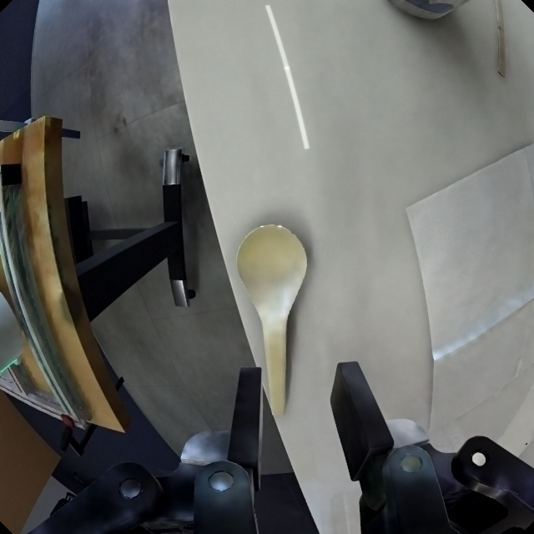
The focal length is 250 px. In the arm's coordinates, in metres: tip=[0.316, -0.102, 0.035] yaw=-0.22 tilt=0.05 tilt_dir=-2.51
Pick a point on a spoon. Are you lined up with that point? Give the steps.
Spoon: at (267, 249)
Going straight down, the gripper lands at: (290, 305)
Offset right in the picture ~ -0.013 m
Offset up in the picture ~ 0.034 m
Picture right, in the arm's axes = (cos(yaw), sin(yaw)) = (cos(-0.22), sin(-0.22)) = (0.976, -0.218)
Picture up, in the arm's axes = (-sin(yaw), cos(yaw)) = (0.218, 0.976)
Move = offset right * picture right + offset up * picture up = -0.013 * (0.976, -0.218) + 0.034 * (0.218, 0.976) = (-0.005, 0.036) m
Goal = tip + move = (0.316, -0.102) + (-0.005, 0.036) = (0.311, -0.066) m
Distance to move = sqrt((-0.005)**2 + 0.036**2) = 0.036 m
Lined up (within 0.02 m)? 0.036 >= 0.02, so no
